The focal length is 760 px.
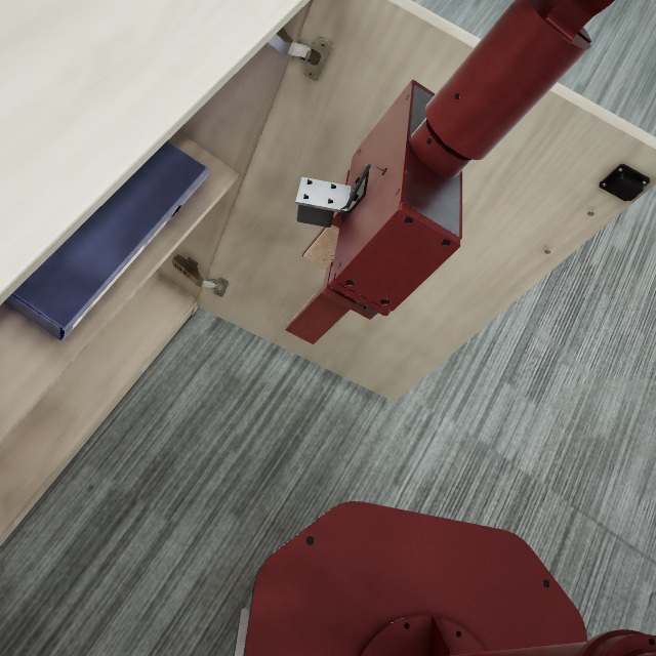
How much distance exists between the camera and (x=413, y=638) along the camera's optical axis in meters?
1.14

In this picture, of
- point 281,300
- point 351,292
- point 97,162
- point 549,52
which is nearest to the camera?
point 549,52

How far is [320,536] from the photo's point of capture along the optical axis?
116.6cm

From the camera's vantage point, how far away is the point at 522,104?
0.41m

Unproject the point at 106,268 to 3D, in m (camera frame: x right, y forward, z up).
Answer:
(-0.276, 0.943, 0.075)

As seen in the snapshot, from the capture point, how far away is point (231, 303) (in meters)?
1.42

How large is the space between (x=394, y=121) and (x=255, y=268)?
816mm

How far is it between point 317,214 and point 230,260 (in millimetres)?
827

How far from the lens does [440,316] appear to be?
48.44 inches

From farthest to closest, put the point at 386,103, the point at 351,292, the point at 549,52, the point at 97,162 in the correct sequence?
1. the point at 386,103
2. the point at 97,162
3. the point at 351,292
4. the point at 549,52

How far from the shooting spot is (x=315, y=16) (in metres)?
0.84

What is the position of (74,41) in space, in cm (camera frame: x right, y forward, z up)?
(-20.6, 61.5, 23.3)

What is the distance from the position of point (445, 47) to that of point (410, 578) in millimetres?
785

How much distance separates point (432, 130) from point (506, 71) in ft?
0.24

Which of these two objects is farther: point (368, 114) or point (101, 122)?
point (368, 114)

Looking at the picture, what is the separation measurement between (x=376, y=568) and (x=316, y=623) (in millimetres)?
128

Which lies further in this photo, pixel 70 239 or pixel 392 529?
pixel 392 529

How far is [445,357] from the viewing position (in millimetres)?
1327

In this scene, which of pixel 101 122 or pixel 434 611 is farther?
pixel 434 611

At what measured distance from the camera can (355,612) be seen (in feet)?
3.72

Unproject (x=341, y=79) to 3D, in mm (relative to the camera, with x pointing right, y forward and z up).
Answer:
(16, 900, 295)

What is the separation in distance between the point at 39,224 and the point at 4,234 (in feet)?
0.08

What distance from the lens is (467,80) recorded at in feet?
1.35
